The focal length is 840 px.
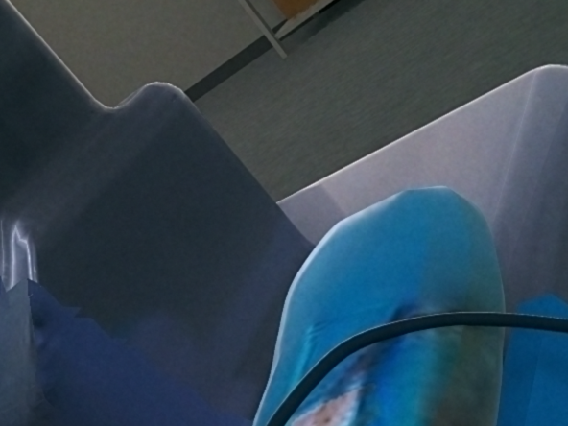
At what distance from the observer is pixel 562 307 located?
400 millimetres

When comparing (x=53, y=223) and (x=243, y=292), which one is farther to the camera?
(x=243, y=292)

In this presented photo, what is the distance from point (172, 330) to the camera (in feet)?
1.615

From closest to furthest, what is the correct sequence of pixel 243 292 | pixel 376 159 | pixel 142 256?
pixel 142 256
pixel 243 292
pixel 376 159

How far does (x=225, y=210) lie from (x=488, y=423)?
28.3 cm

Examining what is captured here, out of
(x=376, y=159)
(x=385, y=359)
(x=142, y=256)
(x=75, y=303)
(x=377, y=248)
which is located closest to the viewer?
(x=385, y=359)

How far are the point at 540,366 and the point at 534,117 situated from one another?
0.307 metres

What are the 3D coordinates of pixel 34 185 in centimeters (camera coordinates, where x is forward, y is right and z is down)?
(48.1, -14.3, -1.5)

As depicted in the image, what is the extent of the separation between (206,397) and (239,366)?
1.41 inches

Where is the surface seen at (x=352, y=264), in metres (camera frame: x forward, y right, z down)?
(0.406, 0.033, 0.025)

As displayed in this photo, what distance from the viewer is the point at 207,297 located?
0.523m

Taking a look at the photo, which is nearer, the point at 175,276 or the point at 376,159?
the point at 175,276

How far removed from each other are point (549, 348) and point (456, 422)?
92 mm

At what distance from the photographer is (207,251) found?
538mm

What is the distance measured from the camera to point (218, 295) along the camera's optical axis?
1.741ft

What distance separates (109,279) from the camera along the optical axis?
473 mm

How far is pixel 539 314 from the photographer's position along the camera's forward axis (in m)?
0.395

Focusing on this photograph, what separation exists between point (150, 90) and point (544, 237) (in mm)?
272

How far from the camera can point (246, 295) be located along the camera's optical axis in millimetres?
549

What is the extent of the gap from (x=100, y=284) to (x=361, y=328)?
17.9 centimetres

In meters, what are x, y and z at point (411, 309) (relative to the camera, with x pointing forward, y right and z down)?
(0.346, 0.052, 0.040)

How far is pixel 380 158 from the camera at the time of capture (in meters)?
0.773
